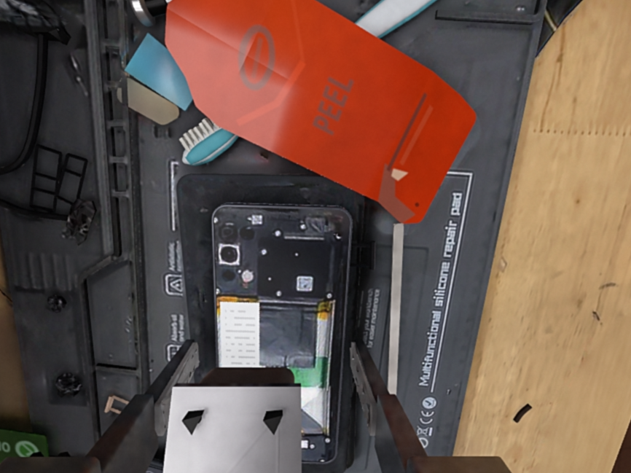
| fingertip centering move for the red plastic film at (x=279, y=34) | right: 0.4 centimetres / up: 16.7 centimetres |
| the black cable at (x=45, y=216) lateral side vs the fingertips | left |
| up/down move to align with the black cable at (x=45, y=216) (tool frame) | up: 7.4 centimetres |
| point (x=465, y=291) left or right of hand | right |
| measured fingertip distance to point (x=624, y=71) | 25.4 centimetres |
